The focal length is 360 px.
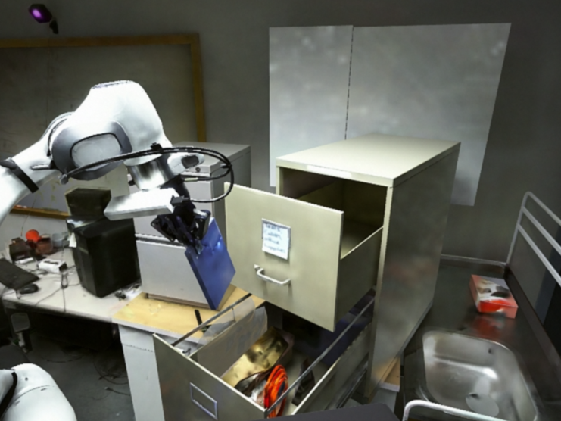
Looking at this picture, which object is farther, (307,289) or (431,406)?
(431,406)

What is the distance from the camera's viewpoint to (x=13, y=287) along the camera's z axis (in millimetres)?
2096

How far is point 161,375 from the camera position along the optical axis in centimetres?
90.0

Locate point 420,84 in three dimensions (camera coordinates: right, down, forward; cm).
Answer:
(60.2, -54.2, 156.0)

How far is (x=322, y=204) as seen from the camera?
1.376m

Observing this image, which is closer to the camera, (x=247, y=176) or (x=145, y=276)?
(x=145, y=276)

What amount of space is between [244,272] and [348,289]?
0.288 metres

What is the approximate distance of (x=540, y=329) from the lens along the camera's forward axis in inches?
58.83

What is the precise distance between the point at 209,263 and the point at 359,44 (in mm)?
1246

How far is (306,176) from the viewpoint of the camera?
1274 mm

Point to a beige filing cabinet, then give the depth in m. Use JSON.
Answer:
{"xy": [383, 256], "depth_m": 0.995}

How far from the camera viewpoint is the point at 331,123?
5.642 feet

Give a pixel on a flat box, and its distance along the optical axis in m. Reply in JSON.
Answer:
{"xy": [484, 299], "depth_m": 1.666}

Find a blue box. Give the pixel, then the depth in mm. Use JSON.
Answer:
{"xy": [214, 264], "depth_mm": 810}

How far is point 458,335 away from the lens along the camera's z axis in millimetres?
1530

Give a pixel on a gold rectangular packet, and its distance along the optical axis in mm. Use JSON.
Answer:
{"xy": [269, 354], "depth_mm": 1053}

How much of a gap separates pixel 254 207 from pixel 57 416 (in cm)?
57.8

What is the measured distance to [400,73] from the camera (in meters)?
1.568

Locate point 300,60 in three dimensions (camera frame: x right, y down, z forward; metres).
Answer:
(0.094, -0.684, 1.662)

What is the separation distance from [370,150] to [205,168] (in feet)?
2.045

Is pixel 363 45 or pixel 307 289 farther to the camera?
pixel 363 45
